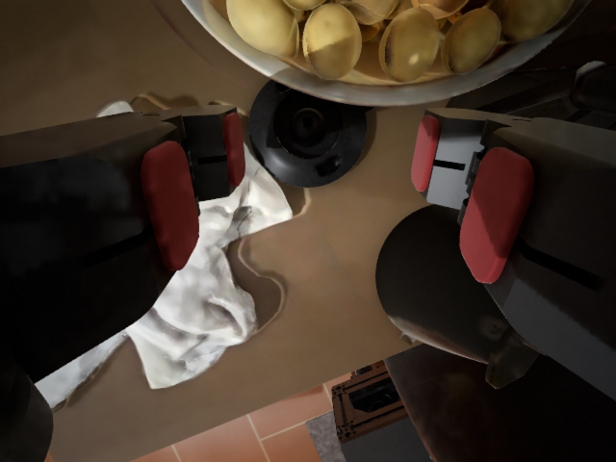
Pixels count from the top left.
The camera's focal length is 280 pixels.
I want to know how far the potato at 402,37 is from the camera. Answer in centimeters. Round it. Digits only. 16
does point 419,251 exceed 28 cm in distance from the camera no
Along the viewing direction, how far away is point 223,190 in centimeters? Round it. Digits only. 14
